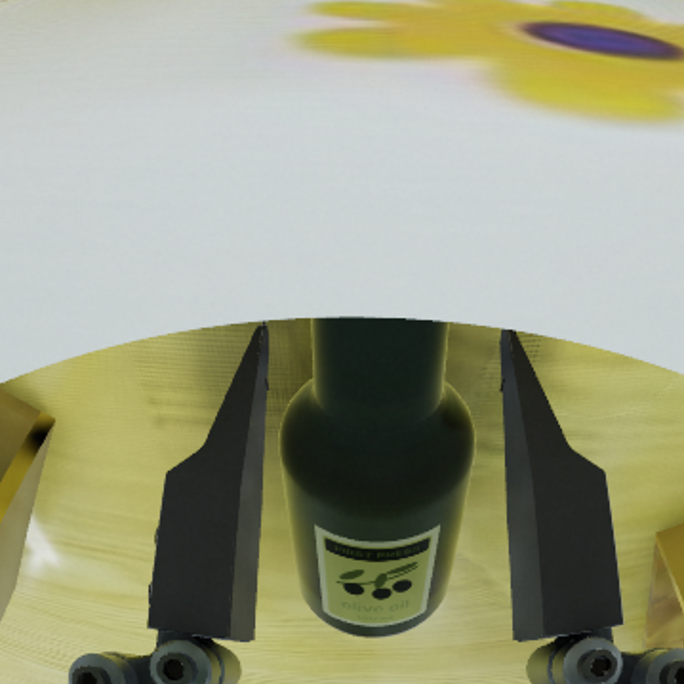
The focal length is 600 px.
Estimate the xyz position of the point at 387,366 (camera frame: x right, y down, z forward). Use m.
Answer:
(0.008, 0.005, 0.112)

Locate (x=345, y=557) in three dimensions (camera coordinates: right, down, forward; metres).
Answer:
(0.001, 0.052, 0.137)

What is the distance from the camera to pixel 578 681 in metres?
0.073

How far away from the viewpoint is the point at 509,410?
0.109 m

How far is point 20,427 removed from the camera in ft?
0.590

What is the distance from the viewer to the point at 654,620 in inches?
10.14

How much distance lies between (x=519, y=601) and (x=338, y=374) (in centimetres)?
5.4

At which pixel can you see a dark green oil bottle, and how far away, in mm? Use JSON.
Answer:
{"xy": [343, 452], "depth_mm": 125}

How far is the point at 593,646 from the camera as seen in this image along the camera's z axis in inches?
2.98

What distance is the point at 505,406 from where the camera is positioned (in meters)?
0.112

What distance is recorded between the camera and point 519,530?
0.098m

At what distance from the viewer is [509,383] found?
109 millimetres
